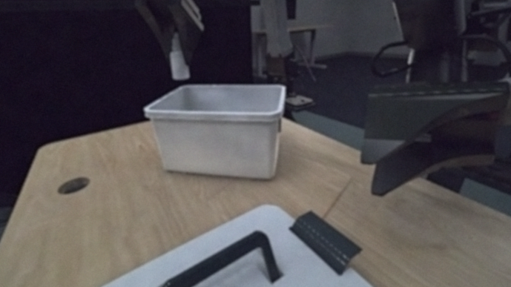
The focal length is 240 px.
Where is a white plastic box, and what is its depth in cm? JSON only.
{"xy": [243, 121], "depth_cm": 36.8}
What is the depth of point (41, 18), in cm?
122.4
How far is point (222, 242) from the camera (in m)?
0.268
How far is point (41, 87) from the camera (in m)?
1.310
